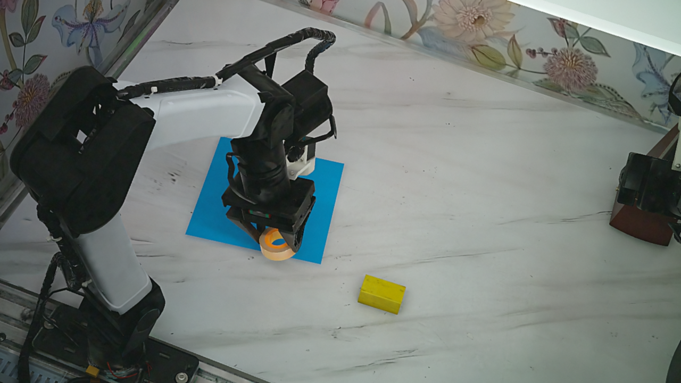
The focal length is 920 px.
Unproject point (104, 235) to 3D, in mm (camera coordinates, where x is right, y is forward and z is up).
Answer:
(-233, 912, -44)

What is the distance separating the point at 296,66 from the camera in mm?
1554

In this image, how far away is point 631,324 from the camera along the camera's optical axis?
4.269ft

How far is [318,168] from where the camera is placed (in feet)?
4.628

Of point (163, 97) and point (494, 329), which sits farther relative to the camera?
point (494, 329)

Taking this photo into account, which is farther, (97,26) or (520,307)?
(97,26)

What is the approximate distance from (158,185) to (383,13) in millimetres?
546

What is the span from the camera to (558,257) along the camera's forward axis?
136.3 cm

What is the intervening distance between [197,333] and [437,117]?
56.2cm

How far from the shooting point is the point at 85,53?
150.9 cm

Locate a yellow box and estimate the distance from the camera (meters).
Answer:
(389,301), 1.242 meters

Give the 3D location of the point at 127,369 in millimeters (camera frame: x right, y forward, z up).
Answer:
(-259, 1121, -216)

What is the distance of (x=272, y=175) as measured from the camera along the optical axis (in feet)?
3.578

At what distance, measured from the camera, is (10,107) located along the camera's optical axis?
134.4 centimetres

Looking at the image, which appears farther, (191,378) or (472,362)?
(472,362)

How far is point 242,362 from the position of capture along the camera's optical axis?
1.184 m

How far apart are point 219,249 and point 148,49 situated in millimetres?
426

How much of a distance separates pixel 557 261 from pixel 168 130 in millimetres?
698
